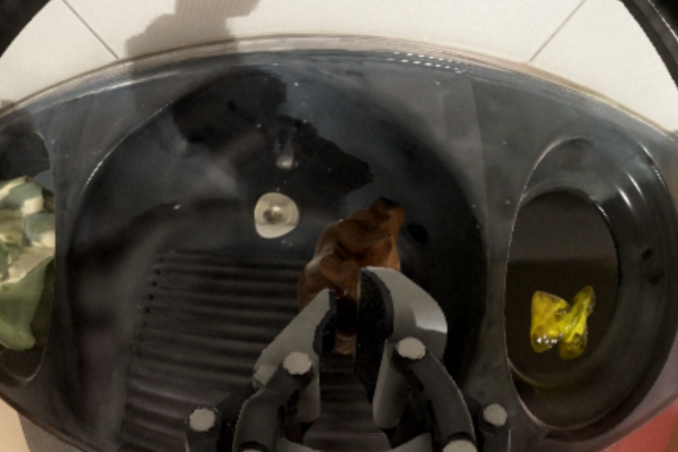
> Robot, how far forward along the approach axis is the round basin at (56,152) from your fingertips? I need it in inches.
7.1 in.
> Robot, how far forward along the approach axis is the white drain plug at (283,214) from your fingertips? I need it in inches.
10.1 in.
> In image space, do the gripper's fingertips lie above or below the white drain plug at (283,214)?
Below.
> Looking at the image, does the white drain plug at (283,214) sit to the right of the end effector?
No.
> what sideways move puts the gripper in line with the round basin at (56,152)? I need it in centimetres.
Left: 37.2 cm.
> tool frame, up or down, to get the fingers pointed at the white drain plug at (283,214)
Down.
